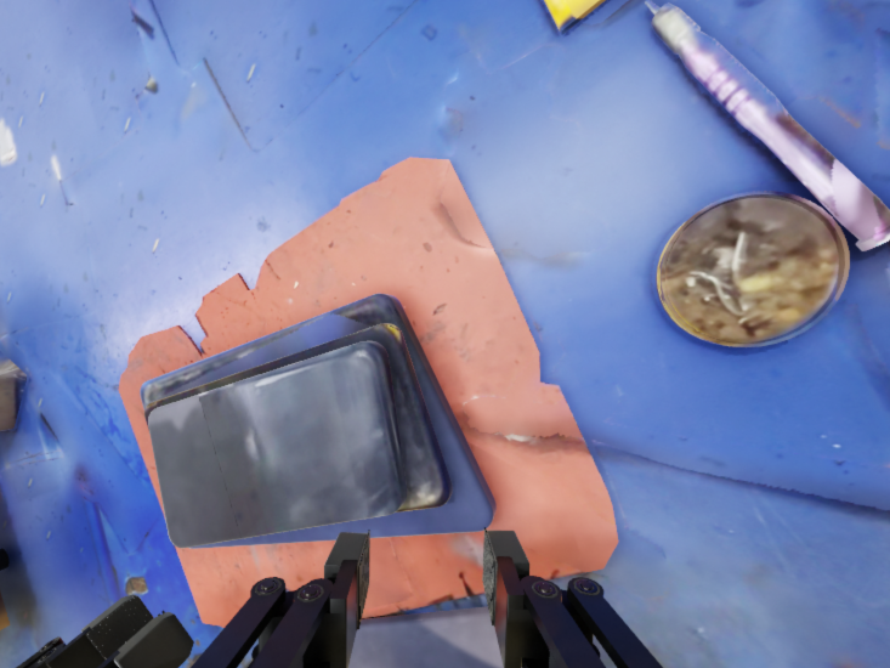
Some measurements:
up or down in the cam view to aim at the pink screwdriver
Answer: up
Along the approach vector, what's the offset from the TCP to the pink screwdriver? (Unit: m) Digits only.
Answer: 0.02
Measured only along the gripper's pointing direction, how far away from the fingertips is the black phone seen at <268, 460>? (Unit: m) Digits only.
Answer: 0.06
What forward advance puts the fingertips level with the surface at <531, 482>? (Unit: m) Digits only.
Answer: 0.05
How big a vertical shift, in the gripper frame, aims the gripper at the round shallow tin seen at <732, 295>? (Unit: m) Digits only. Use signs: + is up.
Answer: 0.08
